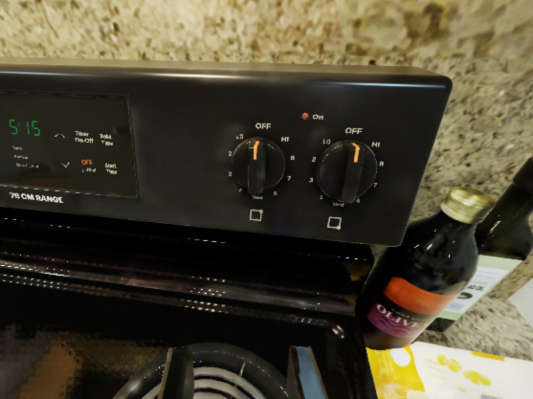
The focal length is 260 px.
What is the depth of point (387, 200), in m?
0.227
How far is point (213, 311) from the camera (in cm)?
35.5
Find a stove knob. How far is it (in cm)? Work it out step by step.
Pixel: (255, 171)
Endpoints: (240, 144), (276, 183)
Apparent size = √((276 - 240)² + (183 - 144)²) = 53 px
Physical size ≈ 4.6 cm
Depth = focal length · physical size / apparent size = 260 · 4.6 / 53 = 22.6 cm
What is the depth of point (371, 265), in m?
0.309
